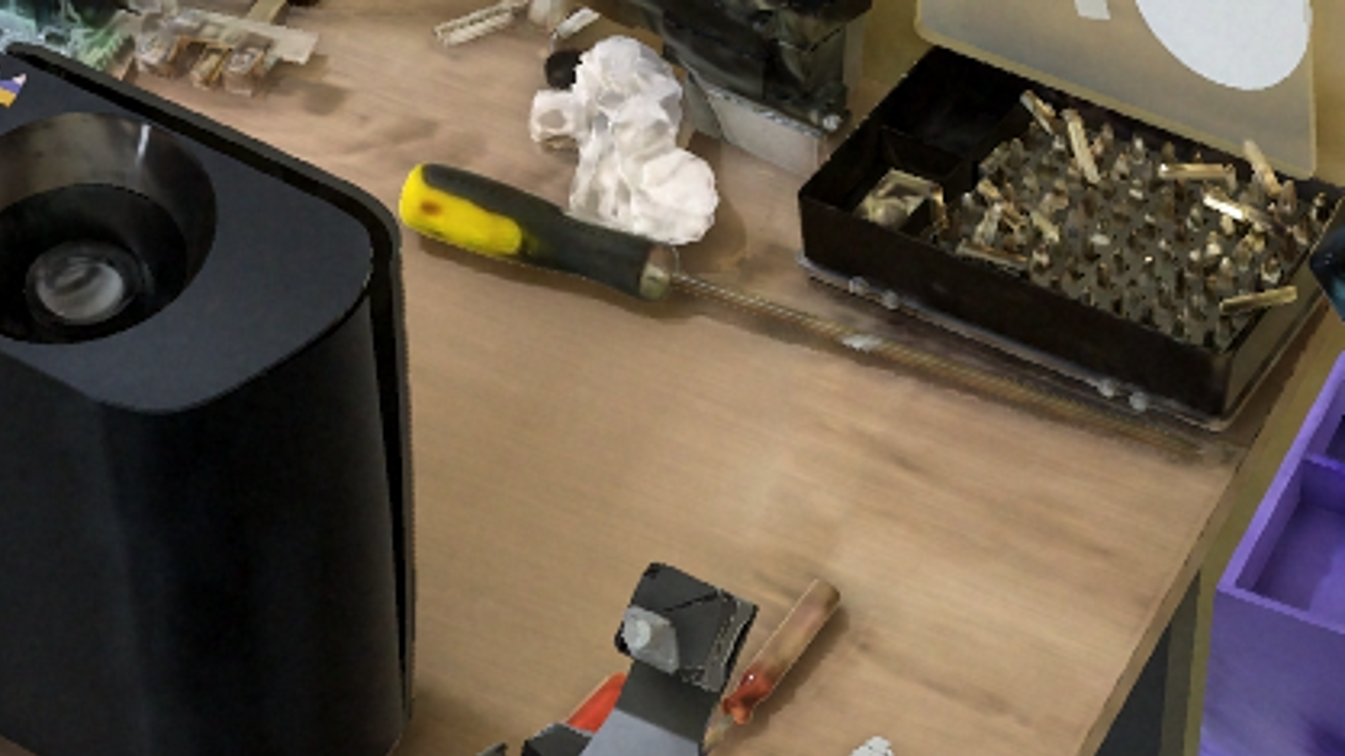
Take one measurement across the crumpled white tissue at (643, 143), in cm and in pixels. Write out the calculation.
Physical span ≈ 5.0 cm
Opposite edges: (573, 183), (691, 116)
Span in the image = √((691 - 573)² + (183 - 116)²) = 136 px
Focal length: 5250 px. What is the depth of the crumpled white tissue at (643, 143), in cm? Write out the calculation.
Depth = focal length × physical span / span in the image = 5250 × 5.0 / 136 = 193.0 cm
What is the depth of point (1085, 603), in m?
1.759
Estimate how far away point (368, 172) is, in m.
1.900
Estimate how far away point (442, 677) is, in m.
1.749
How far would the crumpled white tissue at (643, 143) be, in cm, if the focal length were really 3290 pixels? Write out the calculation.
Depth = focal length × physical span / span in the image = 3290 × 5.0 / 136 = 121.0 cm
